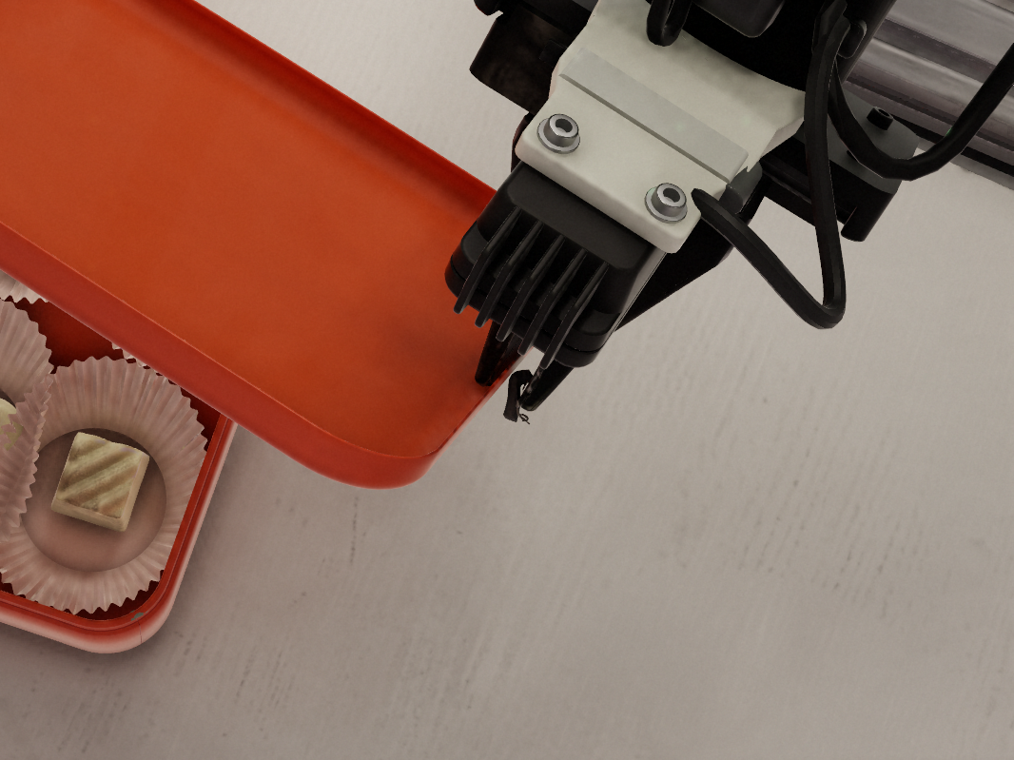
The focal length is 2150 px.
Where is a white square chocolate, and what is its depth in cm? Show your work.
Location: (97, 469)
Opposite edges: (87, 521), (113, 442)
Apparent size = sqrt((113 - 87)^2 + (521 - 442)^2) = 83 px
Real size ≈ 2.7 cm
Depth = focal length * real size / apparent size = 2150 * 2.7 / 83 = 69.9 cm
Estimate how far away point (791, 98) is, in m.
0.467
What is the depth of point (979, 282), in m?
0.752
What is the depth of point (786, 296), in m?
0.424
